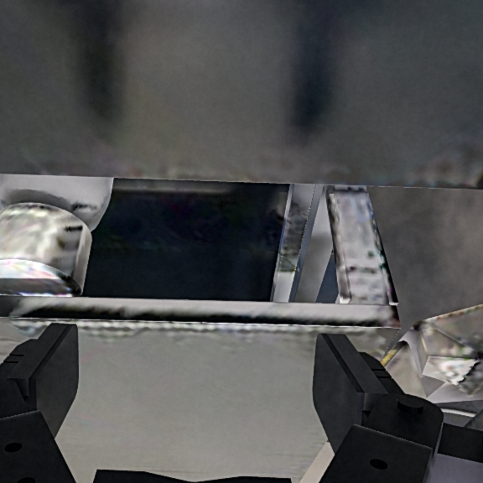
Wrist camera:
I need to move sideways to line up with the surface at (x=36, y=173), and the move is 48 millimeters left.
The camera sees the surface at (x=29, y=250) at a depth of 206 millimeters.
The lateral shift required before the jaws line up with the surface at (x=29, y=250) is 66 millimeters left.
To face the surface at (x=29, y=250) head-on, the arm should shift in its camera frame up.
